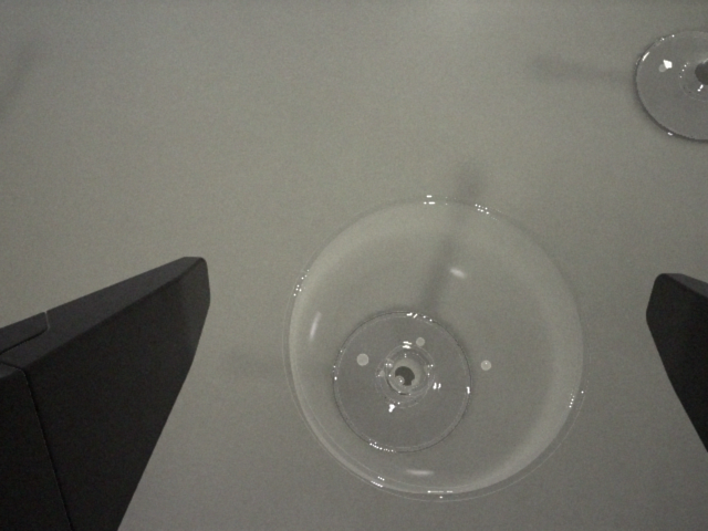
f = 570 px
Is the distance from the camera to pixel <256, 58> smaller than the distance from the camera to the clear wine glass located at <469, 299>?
No.
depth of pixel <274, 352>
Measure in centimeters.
Around 23.3 centimeters.
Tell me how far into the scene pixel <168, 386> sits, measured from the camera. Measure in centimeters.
Around 9.6 centimeters.
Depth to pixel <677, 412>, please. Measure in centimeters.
Around 22.1 centimeters.
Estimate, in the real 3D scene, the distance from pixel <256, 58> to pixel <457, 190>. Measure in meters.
Around 0.114 meters.
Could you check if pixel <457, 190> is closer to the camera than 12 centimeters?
No.
